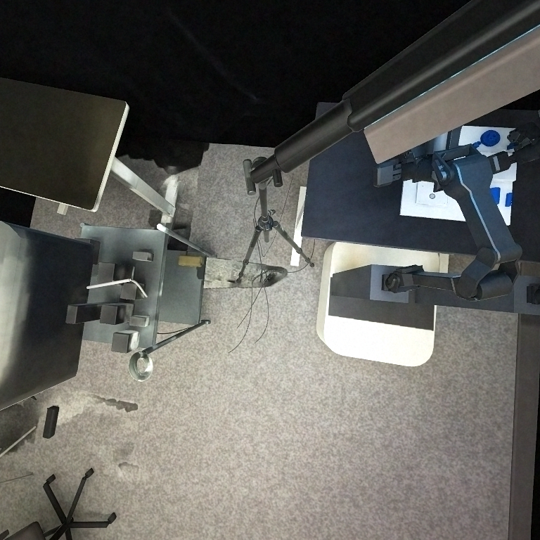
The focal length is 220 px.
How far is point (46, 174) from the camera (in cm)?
108.3
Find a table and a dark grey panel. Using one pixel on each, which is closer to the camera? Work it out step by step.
Table: pixel (74, 136), depth ≈ 108.2 cm
Dark grey panel: pixel (45, 275), depth ≈ 70.6 cm
Compare the depths: 70.6 < 108.2
Answer: dark grey panel
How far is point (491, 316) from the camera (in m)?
1.59
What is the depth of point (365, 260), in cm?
143.0
